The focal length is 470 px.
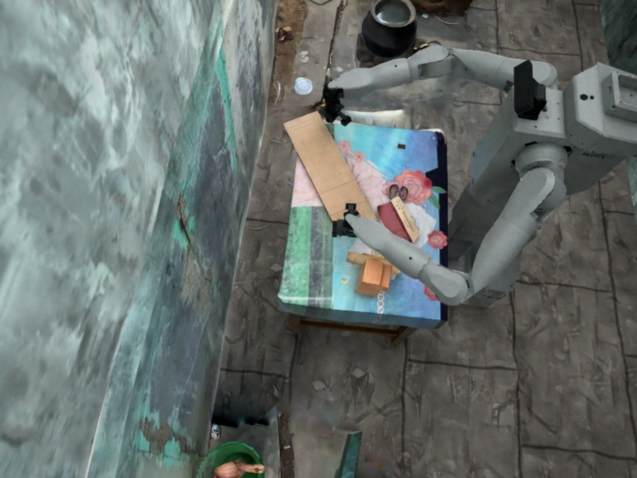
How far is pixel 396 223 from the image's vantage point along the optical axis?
1993 mm

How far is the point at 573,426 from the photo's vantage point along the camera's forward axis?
2.456 metres

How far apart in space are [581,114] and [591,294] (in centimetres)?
174.2

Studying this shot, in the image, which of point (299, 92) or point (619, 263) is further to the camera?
point (299, 92)

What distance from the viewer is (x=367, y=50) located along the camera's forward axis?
322.4cm

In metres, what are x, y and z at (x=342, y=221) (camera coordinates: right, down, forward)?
(0.094, -0.071, 1.853)

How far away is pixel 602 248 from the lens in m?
2.847

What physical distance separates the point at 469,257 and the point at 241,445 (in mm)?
1465

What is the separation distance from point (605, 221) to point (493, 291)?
1123 millimetres

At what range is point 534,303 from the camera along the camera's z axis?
2704 mm

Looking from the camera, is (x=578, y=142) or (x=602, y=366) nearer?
(x=578, y=142)

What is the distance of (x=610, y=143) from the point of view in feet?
4.447

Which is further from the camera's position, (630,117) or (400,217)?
(400,217)

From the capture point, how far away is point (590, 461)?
7.851 ft

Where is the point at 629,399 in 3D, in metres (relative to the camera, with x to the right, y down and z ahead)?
(1.684, 0.868, 2.515)

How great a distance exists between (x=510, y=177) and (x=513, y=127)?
27.6cm

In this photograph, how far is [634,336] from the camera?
2646 mm
